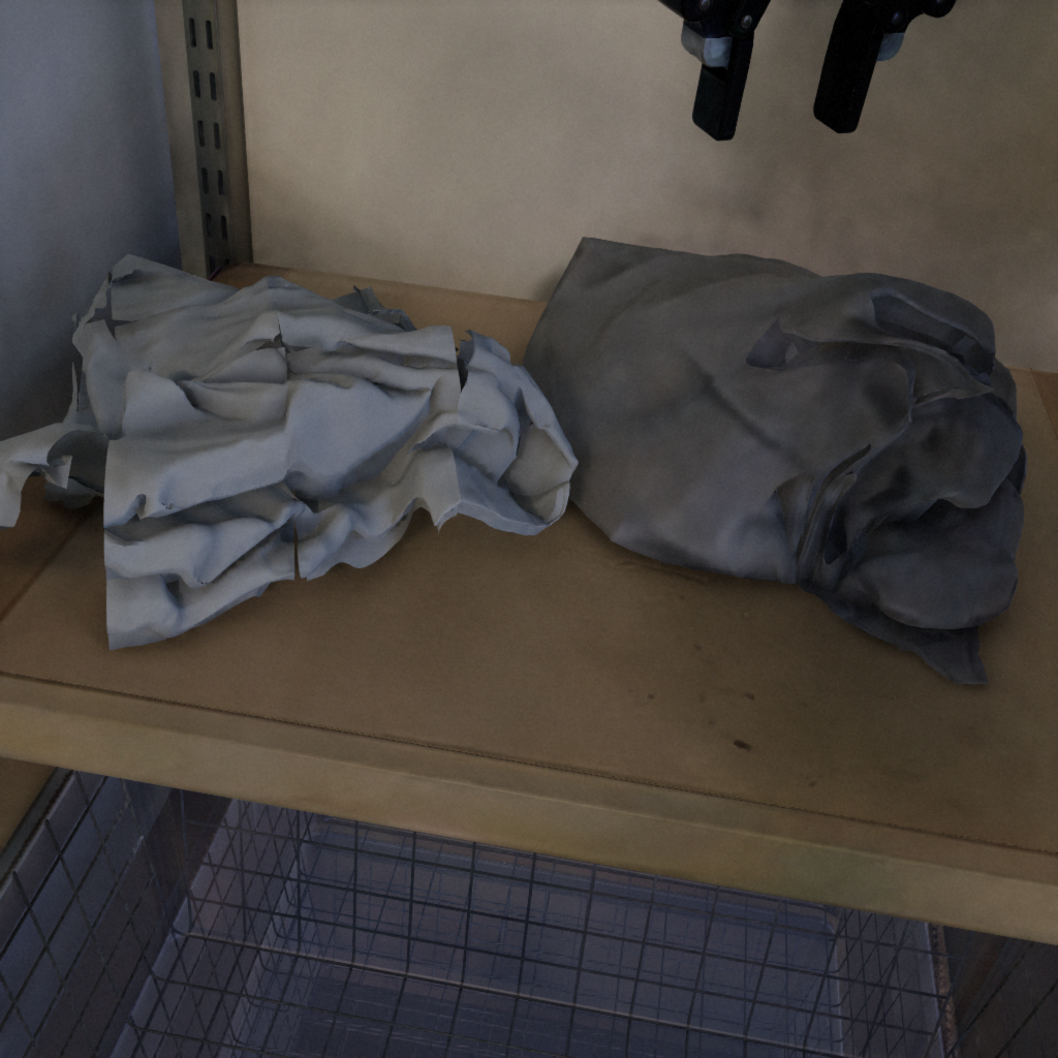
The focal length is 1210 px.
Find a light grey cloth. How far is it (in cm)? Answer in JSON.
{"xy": [356, 377], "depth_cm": 51.4}
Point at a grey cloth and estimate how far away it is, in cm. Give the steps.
Position in the image: (871, 480)
Edge pixels: (732, 575), (856, 272)
Size in pixels = √((856 − 732)² + (575 − 272)²) = 327 px
Real size ≈ 15.2 cm
Depth = focal length × real size ÷ size in pixels = 1210 × 15.2 ÷ 327 = 56.2 cm
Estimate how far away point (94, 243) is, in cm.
75.1
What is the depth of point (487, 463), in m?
0.56
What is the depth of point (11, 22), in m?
0.63
